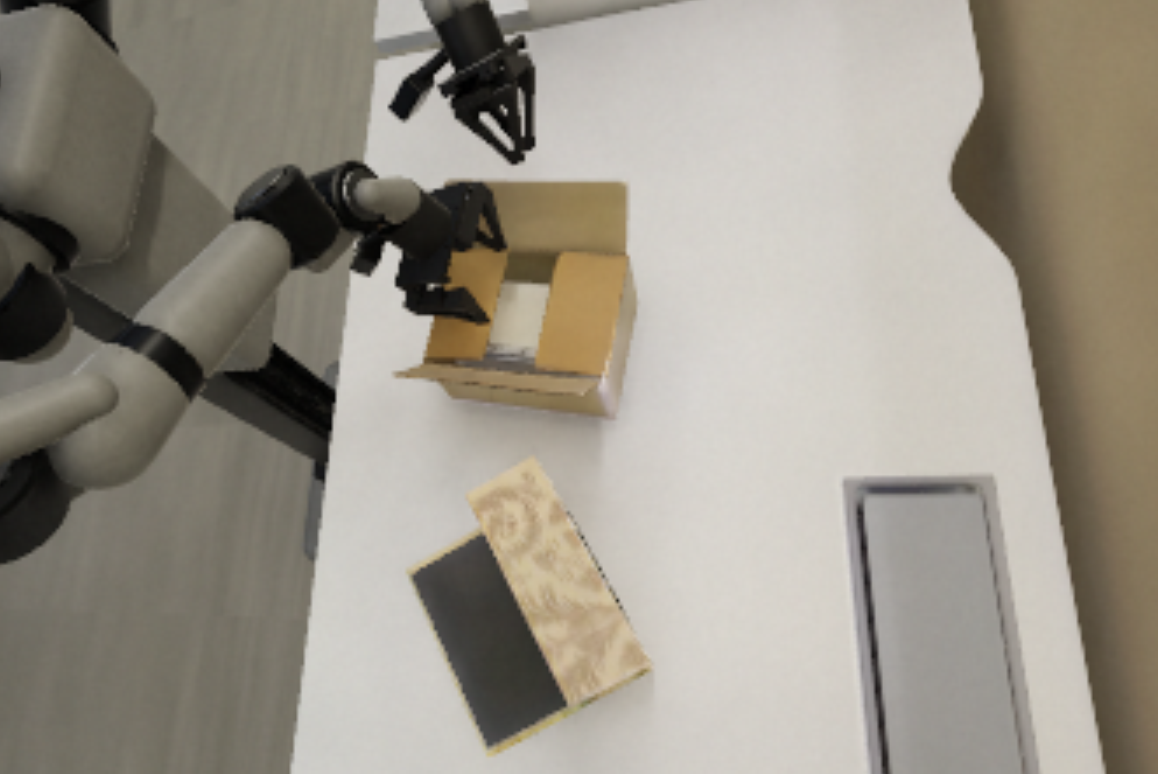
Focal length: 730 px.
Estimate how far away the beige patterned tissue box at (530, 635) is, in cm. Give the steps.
Actual span ≈ 23.3 cm
Edges: (473, 529), (573, 714)
Span in pixels = √((573 - 473)² + (714 - 529)²) = 210 px
Depth = focal length × actual span / span in pixels = 730 × 23.3 / 210 = 81.0 cm
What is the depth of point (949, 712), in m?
0.684
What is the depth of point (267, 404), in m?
1.176
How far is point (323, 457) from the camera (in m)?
1.458
